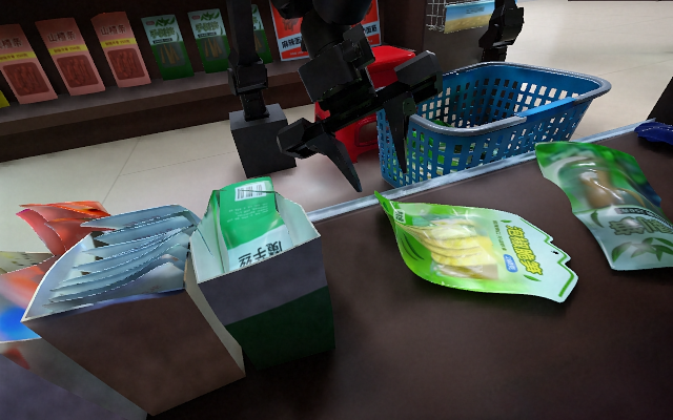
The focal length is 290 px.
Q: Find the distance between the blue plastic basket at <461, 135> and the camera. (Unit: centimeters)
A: about 41.8 cm
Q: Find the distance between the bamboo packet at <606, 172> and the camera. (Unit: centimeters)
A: about 38.0 cm
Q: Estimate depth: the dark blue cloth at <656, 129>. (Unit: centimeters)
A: about 45.2 cm
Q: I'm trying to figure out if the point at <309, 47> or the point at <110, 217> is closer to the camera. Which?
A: the point at <110, 217>
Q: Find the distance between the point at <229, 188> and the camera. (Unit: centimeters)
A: about 32.4 cm
